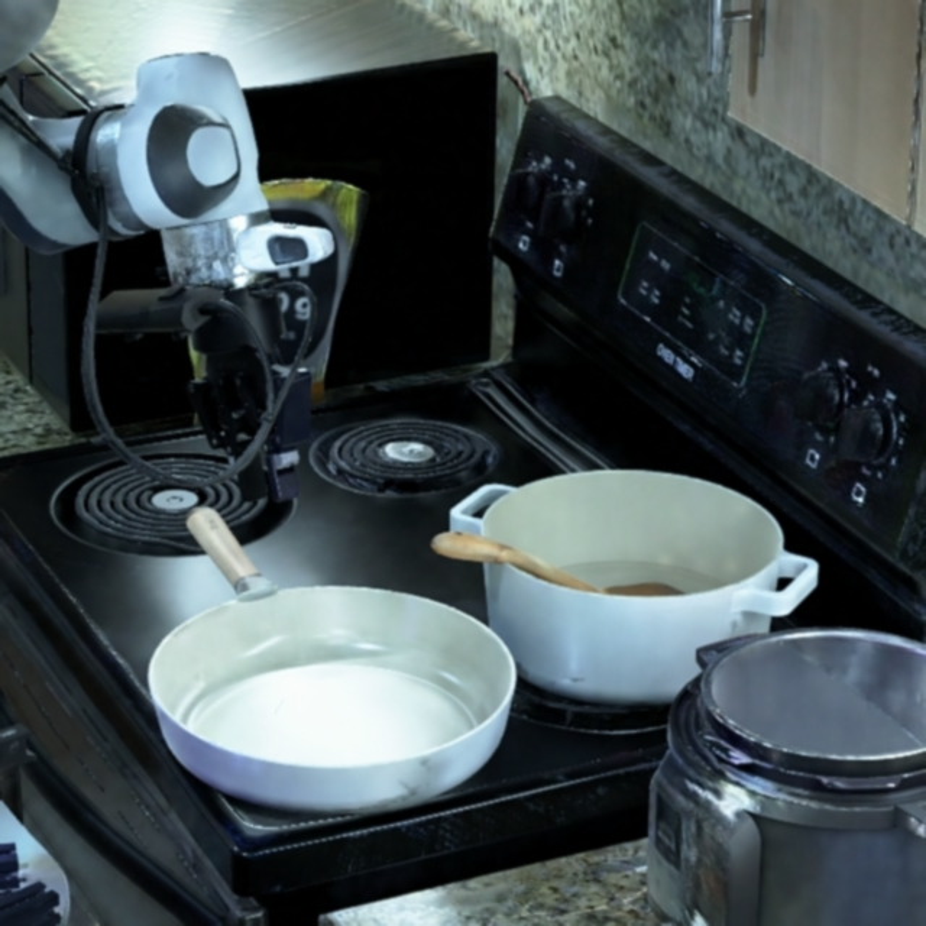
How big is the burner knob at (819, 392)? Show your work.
Actual span ≈ 4.4 cm
Edges: (812, 422), (825, 370)
Span in pixels = √((825 - 812)² + (422 - 370)²) = 54 px
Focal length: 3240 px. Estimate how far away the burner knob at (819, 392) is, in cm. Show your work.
Distance from the camera = focal length × actual span / span in pixels = 3240 × 4.4 / 54 = 264.0 cm
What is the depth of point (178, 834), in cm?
253.4
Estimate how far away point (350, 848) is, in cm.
243.6
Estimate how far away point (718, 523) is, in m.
2.736
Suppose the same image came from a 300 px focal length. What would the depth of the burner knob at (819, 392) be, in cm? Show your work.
Distance from the camera = focal length × actual span / span in pixels = 300 × 4.4 / 54 = 24.4 cm
